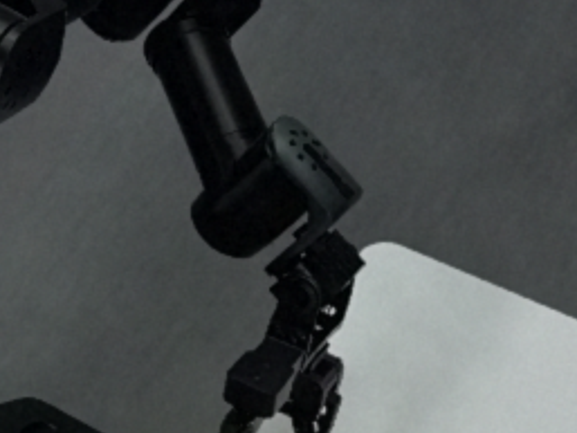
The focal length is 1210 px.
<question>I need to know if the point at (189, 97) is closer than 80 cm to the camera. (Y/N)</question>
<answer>N</answer>
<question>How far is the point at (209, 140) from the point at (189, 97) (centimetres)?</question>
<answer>5 cm</answer>
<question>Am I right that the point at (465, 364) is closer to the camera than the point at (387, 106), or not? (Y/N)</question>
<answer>Y</answer>
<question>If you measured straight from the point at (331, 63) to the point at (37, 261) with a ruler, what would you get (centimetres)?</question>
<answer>75 cm</answer>
